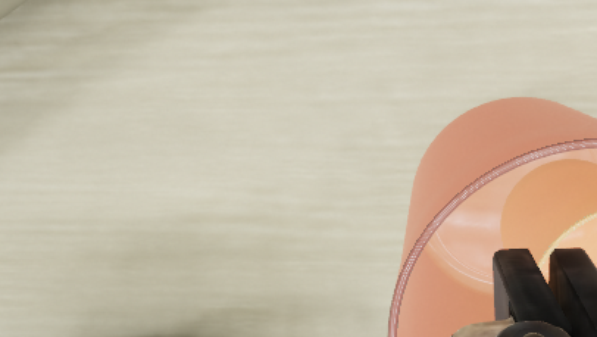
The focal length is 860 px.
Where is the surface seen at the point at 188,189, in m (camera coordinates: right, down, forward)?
(-0.030, 0.006, 0.239)

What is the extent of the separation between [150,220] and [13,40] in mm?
59

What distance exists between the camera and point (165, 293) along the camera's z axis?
24.8cm

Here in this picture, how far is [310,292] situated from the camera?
24.5 cm

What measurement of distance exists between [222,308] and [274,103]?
0.201 ft

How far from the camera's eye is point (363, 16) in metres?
0.222

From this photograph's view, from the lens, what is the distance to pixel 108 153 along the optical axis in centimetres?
23.8

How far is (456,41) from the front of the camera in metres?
0.222

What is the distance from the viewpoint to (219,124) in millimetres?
233

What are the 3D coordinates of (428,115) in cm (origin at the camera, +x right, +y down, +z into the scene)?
(3.5, -1.4, 22.8)

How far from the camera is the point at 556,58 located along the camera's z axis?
221 millimetres

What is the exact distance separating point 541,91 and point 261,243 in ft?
0.286

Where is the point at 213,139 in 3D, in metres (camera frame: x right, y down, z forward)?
(-0.023, -0.008, 0.234)

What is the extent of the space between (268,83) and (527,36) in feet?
0.227

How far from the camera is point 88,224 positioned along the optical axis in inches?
9.59

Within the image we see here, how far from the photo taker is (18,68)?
0.764 ft
